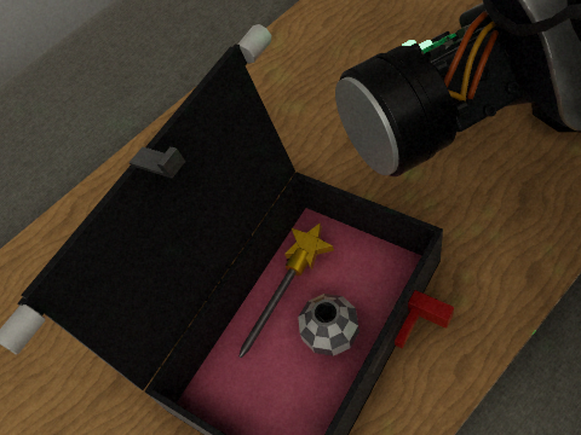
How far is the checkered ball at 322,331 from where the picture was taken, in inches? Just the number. 11.3
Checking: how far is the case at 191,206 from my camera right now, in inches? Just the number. 10.8
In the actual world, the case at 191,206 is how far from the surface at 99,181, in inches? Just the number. 5.7
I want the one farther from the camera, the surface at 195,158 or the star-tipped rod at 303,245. star-tipped rod at 303,245
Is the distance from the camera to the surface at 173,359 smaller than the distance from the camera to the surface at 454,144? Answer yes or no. yes
